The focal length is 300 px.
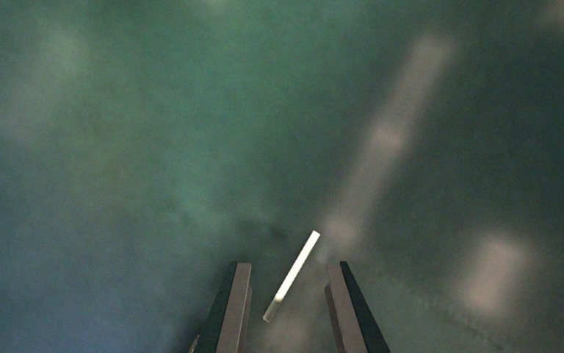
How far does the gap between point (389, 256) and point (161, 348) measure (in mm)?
154

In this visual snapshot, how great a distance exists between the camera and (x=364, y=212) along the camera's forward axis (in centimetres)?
19.6

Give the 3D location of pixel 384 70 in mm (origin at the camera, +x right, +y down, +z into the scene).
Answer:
(71, -73, 207)

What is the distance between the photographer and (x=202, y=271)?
0.19 m

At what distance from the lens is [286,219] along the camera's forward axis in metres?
0.20

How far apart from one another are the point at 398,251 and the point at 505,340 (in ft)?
0.27

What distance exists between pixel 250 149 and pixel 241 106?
3.1cm

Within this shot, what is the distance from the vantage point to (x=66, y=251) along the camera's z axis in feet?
0.64

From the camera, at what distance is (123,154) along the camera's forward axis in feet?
0.66

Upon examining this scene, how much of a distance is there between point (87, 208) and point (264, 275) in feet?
0.41

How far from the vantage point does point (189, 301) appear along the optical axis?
19.0 centimetres

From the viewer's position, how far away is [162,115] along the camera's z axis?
0.20 m

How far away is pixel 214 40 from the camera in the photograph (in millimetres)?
211

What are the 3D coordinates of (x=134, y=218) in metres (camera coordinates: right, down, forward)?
(-0.097, 0.027, 0.196)
